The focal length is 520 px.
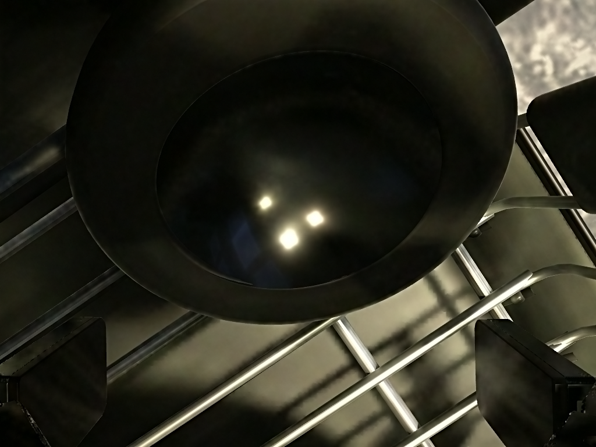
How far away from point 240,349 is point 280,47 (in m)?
0.142

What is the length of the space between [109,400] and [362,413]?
9.9cm

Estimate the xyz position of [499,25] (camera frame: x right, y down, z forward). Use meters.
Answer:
(0.080, -0.079, 0.206)

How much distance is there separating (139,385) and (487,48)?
0.173 meters

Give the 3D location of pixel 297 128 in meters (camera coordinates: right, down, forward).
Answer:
(0.000, -0.021, 0.114)

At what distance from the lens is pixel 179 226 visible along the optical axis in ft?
0.368

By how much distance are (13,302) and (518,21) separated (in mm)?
225

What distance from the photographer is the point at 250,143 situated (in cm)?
11.4

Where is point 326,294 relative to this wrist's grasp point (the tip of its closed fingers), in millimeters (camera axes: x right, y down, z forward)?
(8, -14, -3)

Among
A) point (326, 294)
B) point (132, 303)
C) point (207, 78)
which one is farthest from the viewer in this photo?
point (132, 303)

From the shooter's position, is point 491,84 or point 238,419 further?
point 238,419

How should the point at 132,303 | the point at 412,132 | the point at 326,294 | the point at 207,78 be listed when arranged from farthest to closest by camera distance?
1. the point at 132,303
2. the point at 326,294
3. the point at 412,132
4. the point at 207,78

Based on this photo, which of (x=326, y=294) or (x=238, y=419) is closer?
(x=326, y=294)

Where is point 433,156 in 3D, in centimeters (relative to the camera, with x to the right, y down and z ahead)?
(2.8, -1.4, 10.8)

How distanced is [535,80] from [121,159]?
0.177m

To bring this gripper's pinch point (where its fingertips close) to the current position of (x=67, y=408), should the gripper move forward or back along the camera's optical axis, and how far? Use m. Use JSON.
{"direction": "back", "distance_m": 0.033}

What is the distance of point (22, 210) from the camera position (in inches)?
7.68

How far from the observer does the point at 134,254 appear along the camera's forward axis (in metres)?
0.111

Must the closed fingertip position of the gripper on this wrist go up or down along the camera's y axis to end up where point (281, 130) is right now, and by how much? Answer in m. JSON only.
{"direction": "up", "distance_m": 0.052}

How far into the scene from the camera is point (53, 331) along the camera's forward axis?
103 mm

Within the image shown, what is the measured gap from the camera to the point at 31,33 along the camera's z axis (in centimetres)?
7.8

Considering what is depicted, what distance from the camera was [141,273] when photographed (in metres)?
0.115

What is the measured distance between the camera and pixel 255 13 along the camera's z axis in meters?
0.080

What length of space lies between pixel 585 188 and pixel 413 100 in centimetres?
3.9

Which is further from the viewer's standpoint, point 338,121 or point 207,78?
point 338,121

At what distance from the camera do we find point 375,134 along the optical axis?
4.42 inches

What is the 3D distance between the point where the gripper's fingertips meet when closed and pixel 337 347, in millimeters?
75
